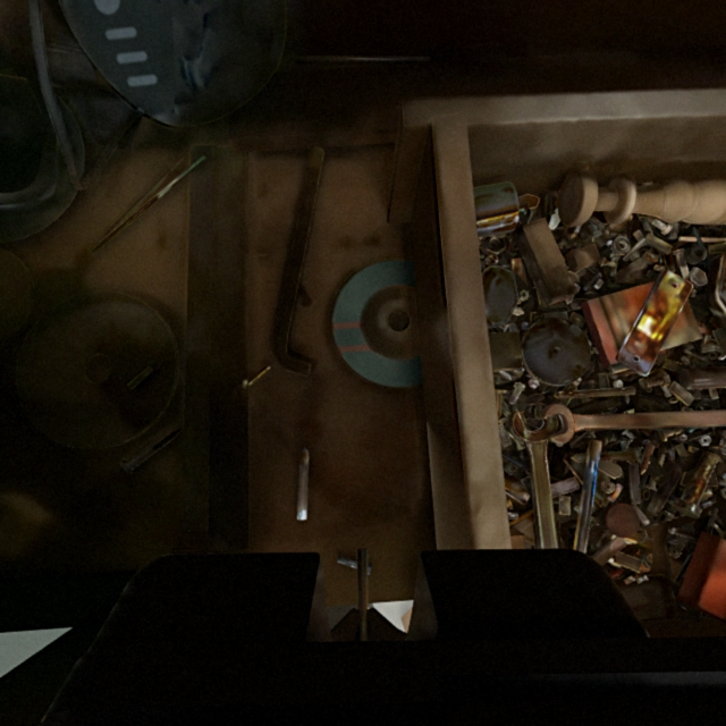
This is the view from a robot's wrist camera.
(1) Which is closer: the open end wrench at x=537, y=448, the long flat dark bar at x=210, y=290? Reply in plain English.
Solution: Pretty sure it's the open end wrench.
(2) Which one is farther, camera-wise: the spot at x=623, y=625 or the translucent round disc at x=84, y=324? Reply in plain English.
Solution: The translucent round disc at x=84, y=324 is deeper.
(3) How much more distant from the viewpoint is the spot at x=686, y=96 than the spot at x=284, y=562? (Unit: centimeters) Reply in plain English.
Solution: It's 19.4 cm farther away.
(4) Say the depth of the spot at x=588, y=530. (Unit: centimeters) Reply in plain English.
Solution: Depth: 27.5 cm.
(5) Please determine how far apart the translucent round disc at x=84, y=324 and the spot at x=686, y=96 are. (Unit: centimeters) Reply in plain English.
Solution: They're about 41.1 cm apart.
(6) Is the spot at x=638, y=531 or the spot at x=115, y=112 the nearer one? Reply in plain English.
Solution: The nearer one is the spot at x=638, y=531.
(7) Along the viewing direction, how far away is the spot at x=166, y=398? (Unit: centimeters) Reply in plain English.
Solution: Roughly 32.6 cm.
(8) Determine the distance from the spot at x=166, y=398 to the spot at x=588, y=530. (Unit: centimeters) Reply in plain English.
Solution: roughly 29.7 cm
